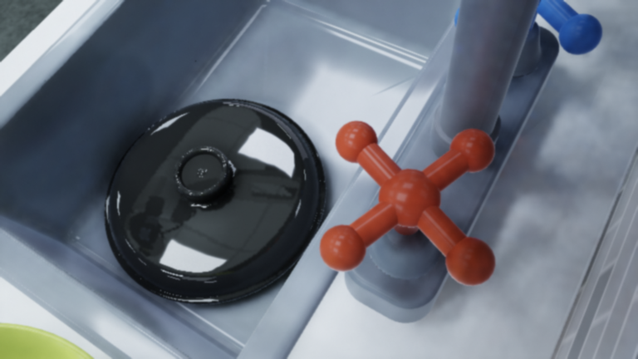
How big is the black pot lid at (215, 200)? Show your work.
Physical span: about 12.1 cm
Edge pixels: (135, 281), (294, 122)
Span in pixels = sqrt((294 - 135)^2 + (281 - 122)^2) = 225 px
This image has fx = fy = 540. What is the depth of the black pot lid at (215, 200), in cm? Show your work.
Depth = focal length * physical span / span in pixels = 540 * 12.1 / 225 = 29.0 cm
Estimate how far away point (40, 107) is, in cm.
26.2
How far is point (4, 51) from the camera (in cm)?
148.3
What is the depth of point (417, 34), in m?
0.32
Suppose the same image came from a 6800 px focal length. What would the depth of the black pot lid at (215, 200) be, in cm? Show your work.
Depth = focal length * physical span / span in pixels = 6800 * 12.1 / 225 = 365.7 cm
